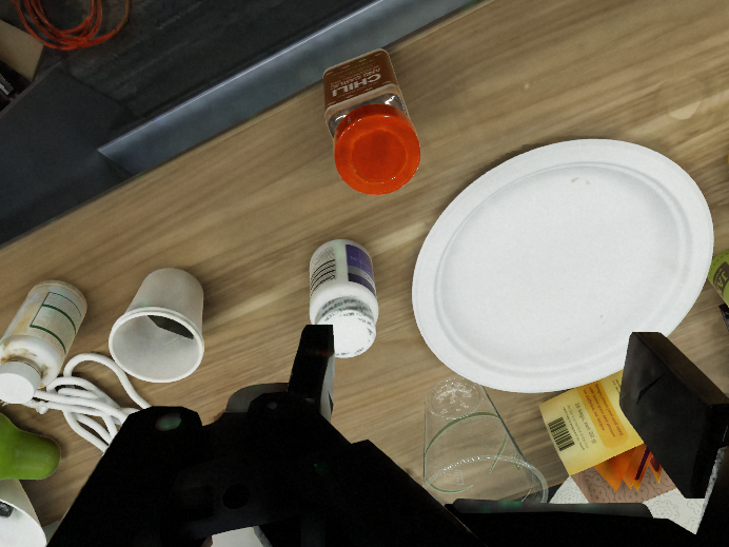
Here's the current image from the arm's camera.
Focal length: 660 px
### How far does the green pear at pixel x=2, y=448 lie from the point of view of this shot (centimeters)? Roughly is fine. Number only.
52

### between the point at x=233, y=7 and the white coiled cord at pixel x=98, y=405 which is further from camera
point at x=233, y=7

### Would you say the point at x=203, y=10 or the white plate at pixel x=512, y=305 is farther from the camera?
point at x=203, y=10

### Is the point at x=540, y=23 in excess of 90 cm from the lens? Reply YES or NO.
NO

